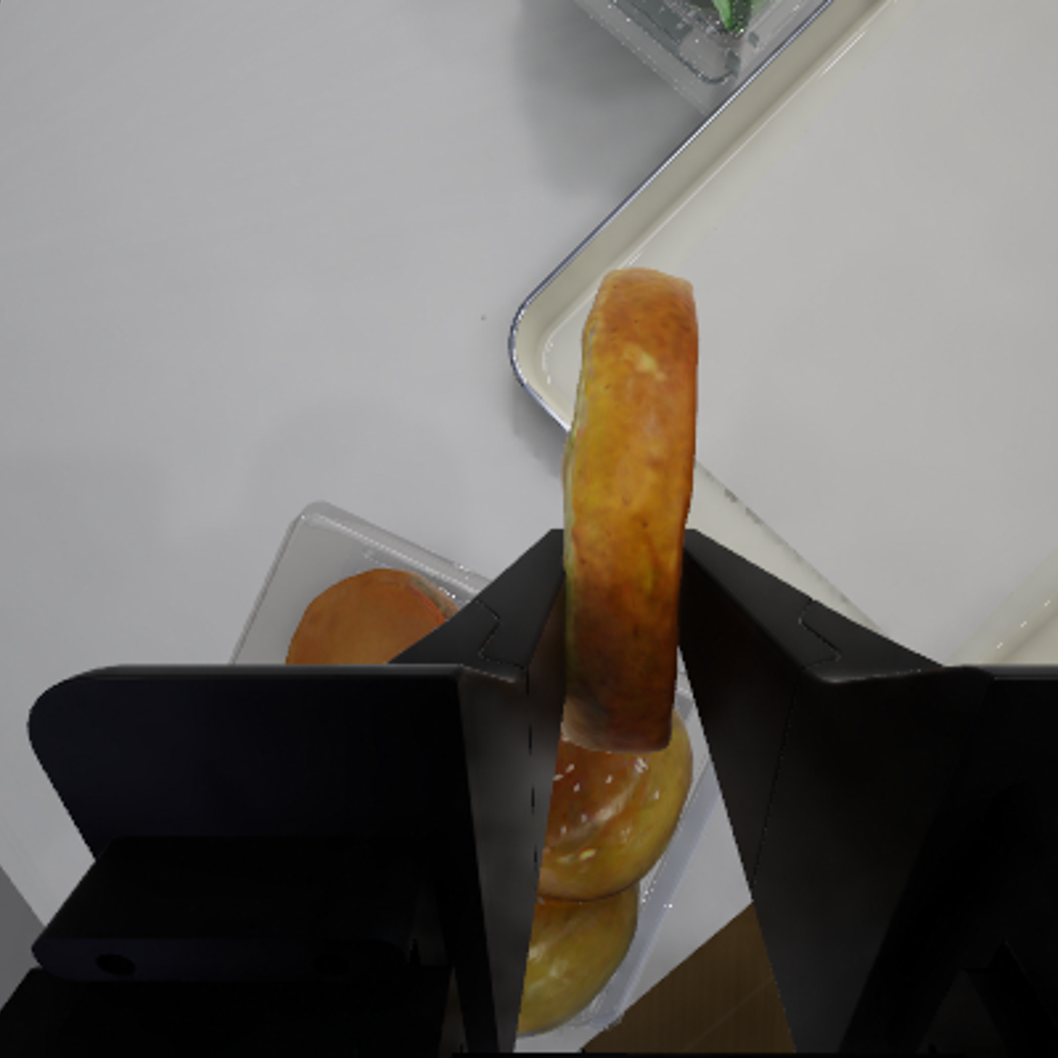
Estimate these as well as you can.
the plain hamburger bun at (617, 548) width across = 1.8 centimetres
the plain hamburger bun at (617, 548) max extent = 8.1 centimetres
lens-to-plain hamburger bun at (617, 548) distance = 8.4 centimetres
